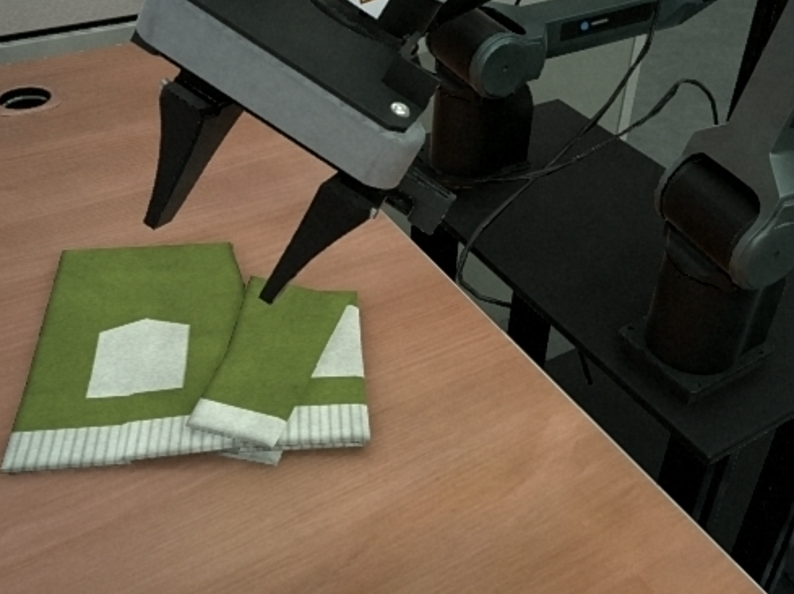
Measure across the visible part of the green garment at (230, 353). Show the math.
Real span ≈ 23.6 cm
Opposite edges: (32, 360), (360, 350)
Apparent span = √((360 − 32)² + (360 − 350)²) = 328 px
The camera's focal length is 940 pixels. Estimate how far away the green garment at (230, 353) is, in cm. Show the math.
Distance from the camera = focal length × real span / apparent span = 940 × 23.6 / 328 = 67.6 cm
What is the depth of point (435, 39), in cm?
87.0
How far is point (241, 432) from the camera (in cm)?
61.9
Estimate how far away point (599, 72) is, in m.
1.667
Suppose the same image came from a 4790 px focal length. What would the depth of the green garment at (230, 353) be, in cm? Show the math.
Distance from the camera = focal length × real span / apparent span = 4790 × 23.6 / 328 = 344.6 cm
